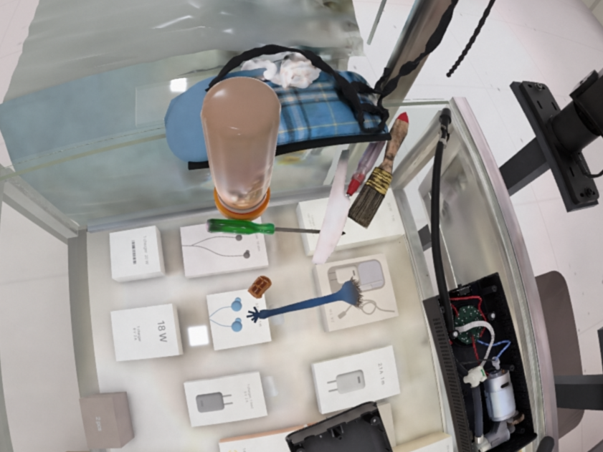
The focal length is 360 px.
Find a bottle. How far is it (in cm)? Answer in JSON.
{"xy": [247, 139], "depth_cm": 20.6}
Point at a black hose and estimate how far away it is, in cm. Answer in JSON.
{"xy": [437, 261], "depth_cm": 30.4}
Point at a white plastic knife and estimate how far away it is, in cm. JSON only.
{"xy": [338, 218], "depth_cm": 33.1}
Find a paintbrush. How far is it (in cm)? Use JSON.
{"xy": [383, 179], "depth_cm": 34.5}
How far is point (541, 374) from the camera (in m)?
0.296
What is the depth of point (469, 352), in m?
0.304
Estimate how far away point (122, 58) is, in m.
0.482
